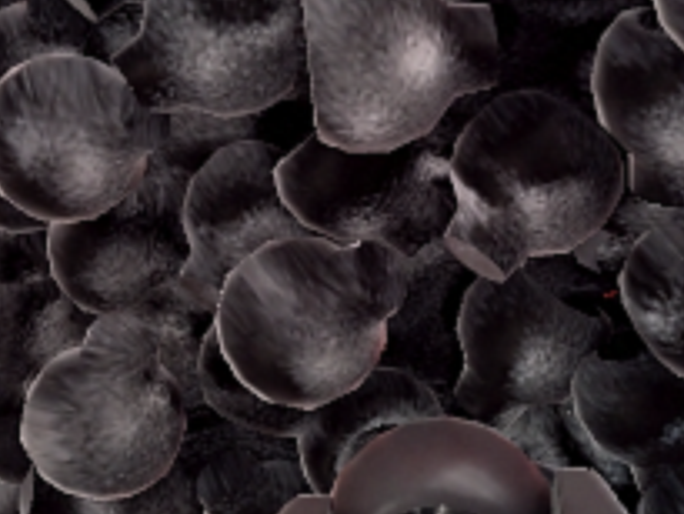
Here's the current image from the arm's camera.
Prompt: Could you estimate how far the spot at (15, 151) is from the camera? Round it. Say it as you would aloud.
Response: Fifteen centimetres

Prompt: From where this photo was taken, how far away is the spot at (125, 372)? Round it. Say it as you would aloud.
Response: Fifteen centimetres

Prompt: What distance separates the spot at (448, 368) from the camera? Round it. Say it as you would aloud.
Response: Seventeen centimetres

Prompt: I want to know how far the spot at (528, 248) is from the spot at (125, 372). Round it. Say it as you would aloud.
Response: Five centimetres

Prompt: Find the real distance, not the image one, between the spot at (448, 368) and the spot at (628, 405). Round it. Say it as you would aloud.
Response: Three centimetres

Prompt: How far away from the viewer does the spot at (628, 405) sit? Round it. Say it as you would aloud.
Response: Fifteen centimetres

